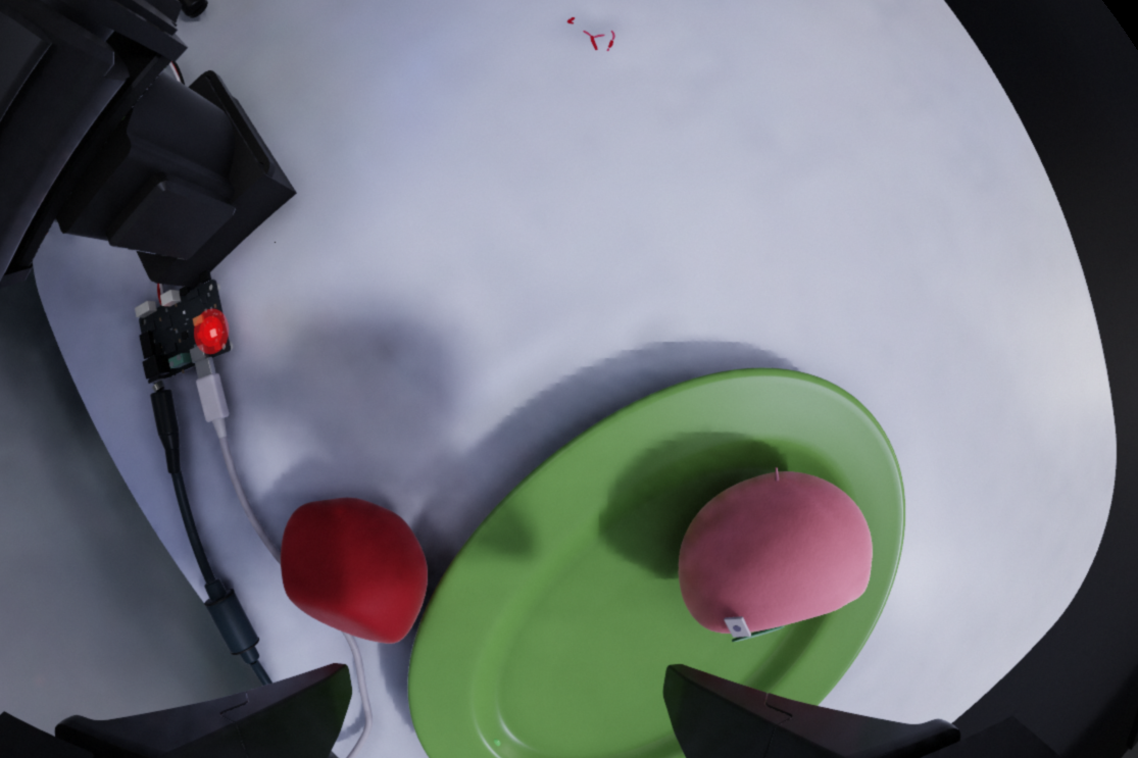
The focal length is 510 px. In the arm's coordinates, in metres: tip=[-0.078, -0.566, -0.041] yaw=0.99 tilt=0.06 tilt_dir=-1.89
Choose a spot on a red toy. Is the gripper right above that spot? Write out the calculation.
Red toy: at (356, 593)
Going straight down, the gripper lands at: (516, 594)
Error right in the picture ≈ -0.047 m
Error up in the picture ≈ 0.015 m
Picture right, in the arm's axes = (cos(yaw), sin(yaw)) = (cos(0.99), sin(0.99)) = (0.549, 0.836)
Picture up, in the arm's axes = (-sin(yaw), cos(yaw)) = (-0.836, 0.549)
Move = error right × picture right + error up × picture up = -0.047 × (0.549, 0.836) + 0.015 × (-0.836, 0.549) = (-0.038, -0.031) m
New position = tip + move = (-0.078, -0.566) + (-0.038, -0.031) = (-0.116, -0.597) m
Length of the move = √((-0.038)² + (-0.031)²) = 0.049 m
Lined up (within 0.02 m)? 0.049 ≥ 0.02, so no
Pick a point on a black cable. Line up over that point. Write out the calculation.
Black cable: at (230, 617)
Going straight down, the gripper lands at: (516, 594)
Error right in the picture ≈ -0.125 m
Error up in the picture ≈ -0.023 m
Picture right, in the arm's axes = (cos(yaw), sin(yaw)) = (cos(0.99), sin(0.99)) = (0.549, 0.836)
Picture up, in the arm's axes = (-sin(yaw), cos(yaw)) = (-0.836, 0.549)
Move = error right × picture right + error up × picture up = -0.125 × (0.549, 0.836) + (-0.023) × (-0.836, 0.549) = (-0.049, -0.117) m
New position = tip + move = (-0.078, -0.566) + (-0.049, -0.117) = (-0.127, -0.683) m
Length of the move = √((-0.049)² + (-0.117)²) = 0.127 m
Already lined up (within 0.02 m)? 0.127 ≥ 0.02, so no
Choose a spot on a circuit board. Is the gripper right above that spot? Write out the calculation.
Circuit board: at (192, 316)
Going straight down, the gripper lands at: (516, 594)
Error right in the picture ≈ -0.133 m
Error up in the picture ≈ 0.106 m
Picture right, in the arm's axes = (cos(yaw), sin(yaw)) = (cos(0.99), sin(0.99)) = (0.549, 0.836)
Picture up, in the arm's axes = (-sin(yaw), cos(yaw)) = (-0.836, 0.549)
Move = error right × picture right + error up × picture up = -0.133 × (0.549, 0.836) + 0.106 × (-0.836, 0.549) = (-0.162, -0.053) m
New position = tip + move = (-0.078, -0.566) + (-0.162, -0.053) = (-0.240, -0.619) m
Length of the move = √((-0.162)² + (-0.053)²) = 0.170 m
Lined up (within 0.02 m)? 0.170 ≥ 0.02, so no
